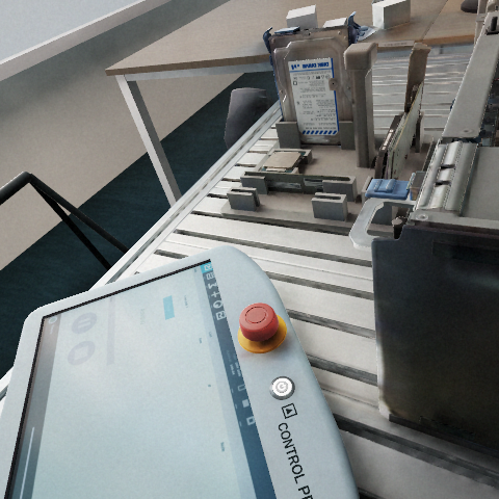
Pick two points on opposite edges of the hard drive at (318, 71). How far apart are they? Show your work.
Actual size ≈ 15.0 cm
Edge pixels: (310, 28), (332, 145)
Apparent size = √((332 − 310)² + (145 − 28)²) = 119 px
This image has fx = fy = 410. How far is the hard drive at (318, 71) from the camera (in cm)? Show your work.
Distance from the camera = focal length × actual size / apparent size = 410 × 15.0 / 119 = 51.7 cm
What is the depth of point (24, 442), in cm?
28.9
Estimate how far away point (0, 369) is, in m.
1.573
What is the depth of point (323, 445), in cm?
24.0
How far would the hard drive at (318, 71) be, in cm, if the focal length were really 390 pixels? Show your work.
Distance from the camera = focal length × actual size / apparent size = 390 × 15.0 / 119 = 49.2 cm
